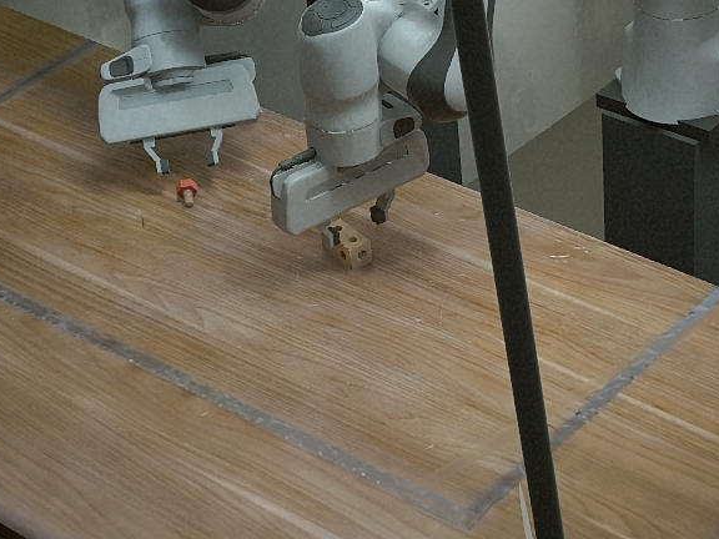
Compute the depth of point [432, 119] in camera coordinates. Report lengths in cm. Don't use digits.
two hundred nineteen centimetres
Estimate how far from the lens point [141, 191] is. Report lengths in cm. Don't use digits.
two hundred fifty-three centimetres
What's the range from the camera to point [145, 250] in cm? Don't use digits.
two hundred forty-two centimetres
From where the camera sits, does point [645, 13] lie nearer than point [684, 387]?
nope
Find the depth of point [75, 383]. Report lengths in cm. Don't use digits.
two hundred twenty-three centimetres
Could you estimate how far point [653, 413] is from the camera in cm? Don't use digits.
two hundred ten centimetres
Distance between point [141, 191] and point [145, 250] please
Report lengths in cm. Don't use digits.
thirteen centimetres
